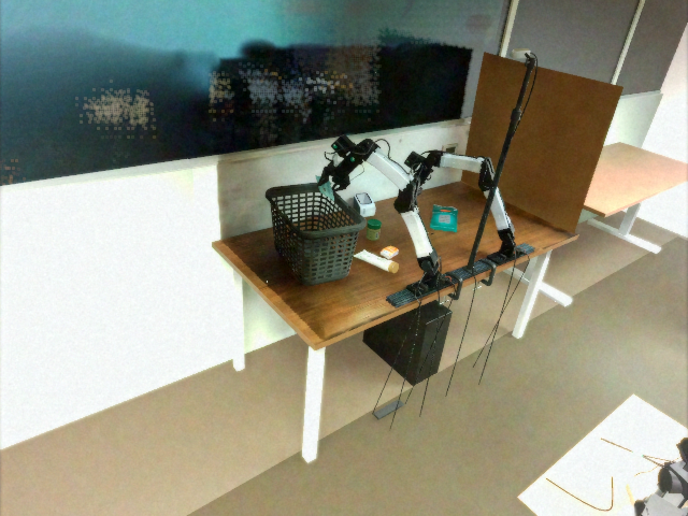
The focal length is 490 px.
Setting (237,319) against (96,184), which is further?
(237,319)

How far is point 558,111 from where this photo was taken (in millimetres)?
2459

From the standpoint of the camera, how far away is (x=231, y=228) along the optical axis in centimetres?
225.0

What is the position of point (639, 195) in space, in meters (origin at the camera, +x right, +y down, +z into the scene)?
(1.899, -0.405, 3.183)

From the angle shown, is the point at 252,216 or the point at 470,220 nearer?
the point at 252,216

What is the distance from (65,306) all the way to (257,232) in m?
0.848

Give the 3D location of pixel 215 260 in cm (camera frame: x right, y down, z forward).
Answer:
(-59.3, 1.2, 228.1)

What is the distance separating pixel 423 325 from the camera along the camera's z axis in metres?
2.384

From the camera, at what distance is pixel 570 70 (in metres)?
3.347

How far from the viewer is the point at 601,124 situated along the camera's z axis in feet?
7.576

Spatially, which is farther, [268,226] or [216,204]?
[268,226]

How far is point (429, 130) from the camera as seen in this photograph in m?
2.735

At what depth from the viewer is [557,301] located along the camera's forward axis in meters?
3.361

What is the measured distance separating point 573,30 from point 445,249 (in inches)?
75.29

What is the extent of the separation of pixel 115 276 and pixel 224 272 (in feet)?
1.598

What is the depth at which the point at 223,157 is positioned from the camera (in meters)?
2.092

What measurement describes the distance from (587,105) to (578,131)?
0.412ft
